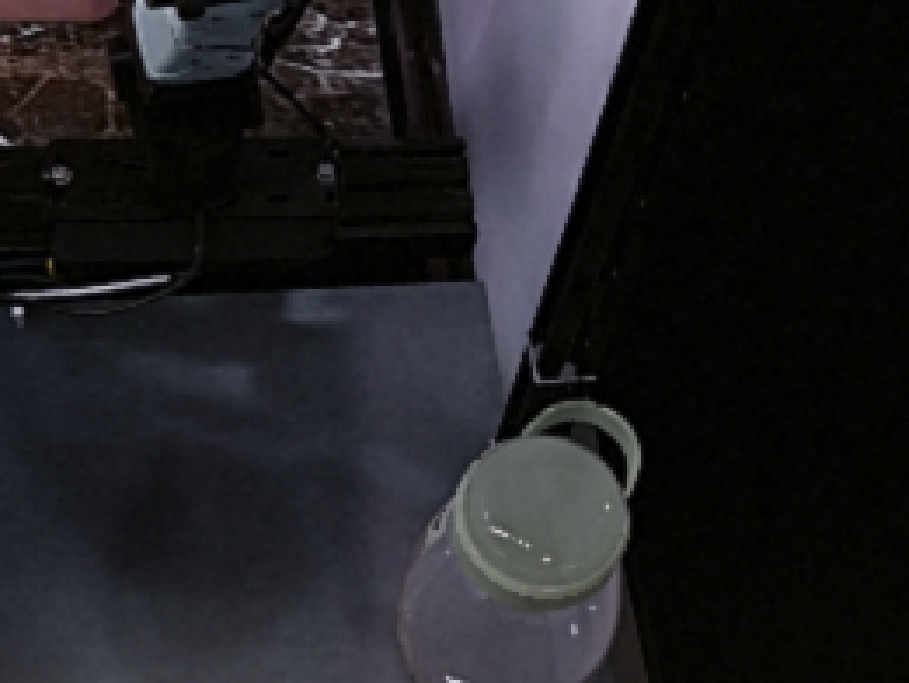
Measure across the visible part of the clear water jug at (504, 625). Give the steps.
Physical span ≈ 11.8 cm
Opposite edges: (401, 584), (601, 664)
Apparent span = √((601 − 401)² + (664 − 584)²) = 215 px
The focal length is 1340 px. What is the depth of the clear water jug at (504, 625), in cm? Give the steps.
Depth = focal length × physical span ÷ apparent span = 1340 × 11.8 ÷ 215 = 73.5 cm
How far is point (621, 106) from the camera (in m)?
0.59
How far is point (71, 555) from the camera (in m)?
0.77
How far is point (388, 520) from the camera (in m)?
0.83
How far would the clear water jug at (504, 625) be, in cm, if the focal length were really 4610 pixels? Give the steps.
Depth = focal length × physical span ÷ apparent span = 4610 × 11.8 ÷ 215 = 253.0 cm
